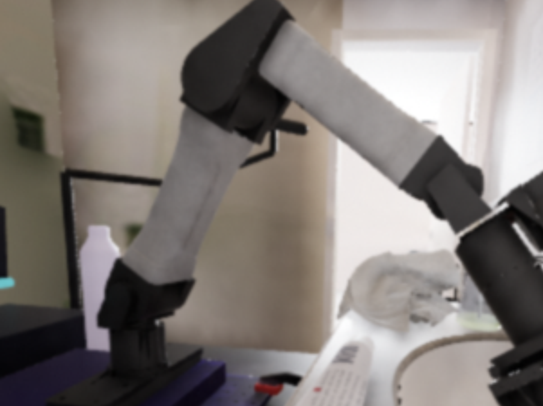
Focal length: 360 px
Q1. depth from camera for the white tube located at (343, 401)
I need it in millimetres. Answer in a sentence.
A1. The white tube located at (343, 401) appears at a camera distance of 259 mm.

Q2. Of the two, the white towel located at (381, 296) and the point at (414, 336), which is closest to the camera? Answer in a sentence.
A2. For the white towel located at (381, 296) versus the point at (414, 336), closer to the camera is the point at (414, 336).

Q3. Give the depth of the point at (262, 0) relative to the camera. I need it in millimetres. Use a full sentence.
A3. The distance from the camera to the point at (262, 0) comes out to 374 mm.

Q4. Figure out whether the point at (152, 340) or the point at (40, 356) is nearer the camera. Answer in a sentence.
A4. Of the point at (152, 340) and the point at (40, 356), the one nearer the lens is the point at (152, 340).

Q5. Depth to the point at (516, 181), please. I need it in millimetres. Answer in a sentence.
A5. The point at (516, 181) lies at roughly 1370 mm from the camera.

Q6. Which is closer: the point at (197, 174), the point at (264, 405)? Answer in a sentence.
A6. Between the point at (197, 174) and the point at (264, 405), the one closer to the camera is the point at (197, 174).

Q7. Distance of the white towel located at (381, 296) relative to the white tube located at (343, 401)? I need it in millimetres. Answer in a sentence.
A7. The vector from the white tube located at (343, 401) to the white towel located at (381, 296) has a length of 311 mm.

